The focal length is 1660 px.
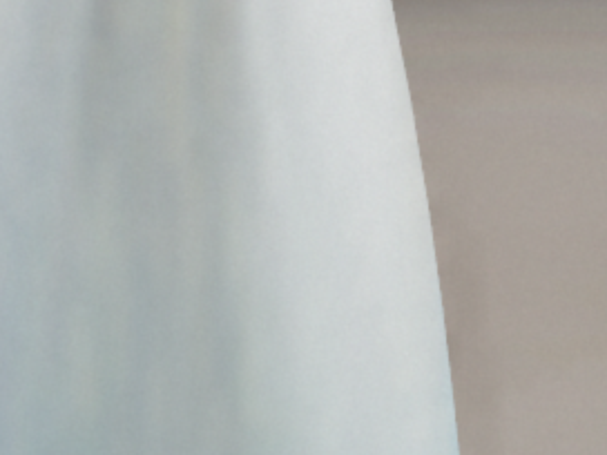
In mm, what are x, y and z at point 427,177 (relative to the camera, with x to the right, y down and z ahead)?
(20, -8, 268)

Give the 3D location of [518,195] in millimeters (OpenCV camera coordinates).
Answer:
(34, -5, 264)

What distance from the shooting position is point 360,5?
0.051 m

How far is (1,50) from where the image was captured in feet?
0.151

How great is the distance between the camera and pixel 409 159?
59 millimetres

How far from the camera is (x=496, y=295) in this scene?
242 millimetres

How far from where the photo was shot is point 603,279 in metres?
0.245

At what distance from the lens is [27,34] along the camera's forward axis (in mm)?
43

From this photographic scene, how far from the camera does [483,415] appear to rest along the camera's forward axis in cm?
22.0

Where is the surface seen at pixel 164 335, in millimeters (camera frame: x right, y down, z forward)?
(-4, 3, 44)

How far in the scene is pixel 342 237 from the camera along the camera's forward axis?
0.048 meters

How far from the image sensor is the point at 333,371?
0.162 feet
